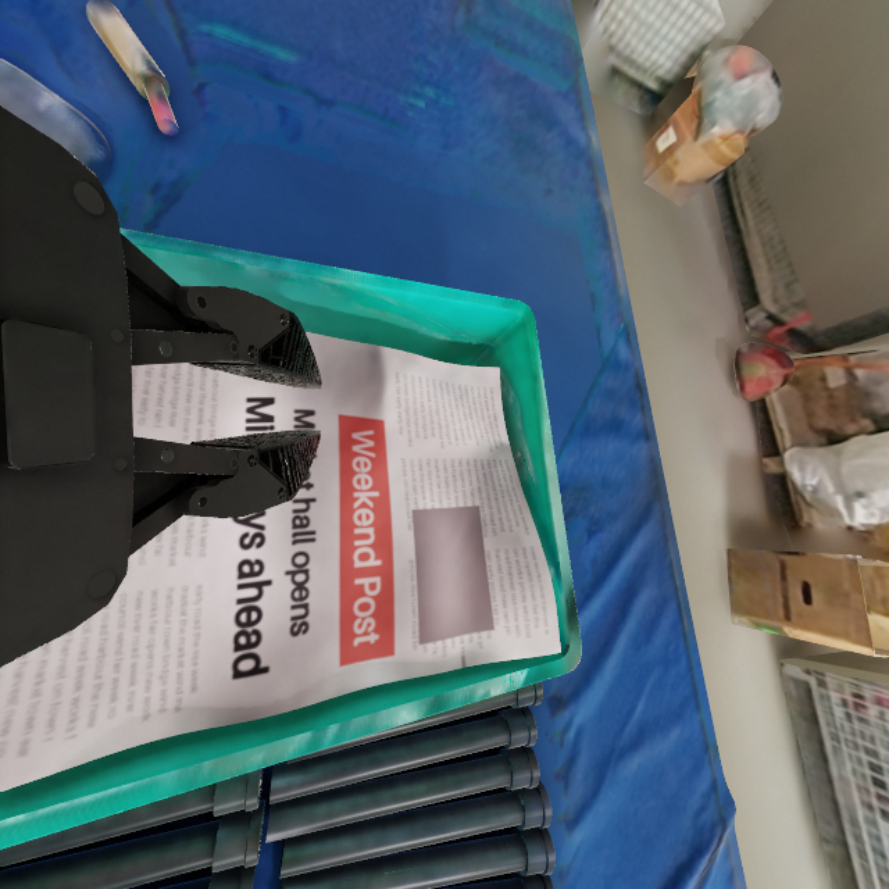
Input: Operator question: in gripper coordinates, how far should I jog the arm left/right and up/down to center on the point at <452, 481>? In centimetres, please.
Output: Right by 7.1 centimeters, down by 5.4 centimeters
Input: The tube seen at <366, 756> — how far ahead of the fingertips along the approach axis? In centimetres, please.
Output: 9.0 centimeters
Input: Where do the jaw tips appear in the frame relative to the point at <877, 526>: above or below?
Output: Above
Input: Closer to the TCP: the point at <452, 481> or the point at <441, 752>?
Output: The point at <452, 481>
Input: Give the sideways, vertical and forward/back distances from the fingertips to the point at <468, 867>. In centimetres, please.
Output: Right by 8.5 centimeters, down by 41.0 centimeters, forward by 9.8 centimeters
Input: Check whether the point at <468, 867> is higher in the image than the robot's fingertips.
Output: No
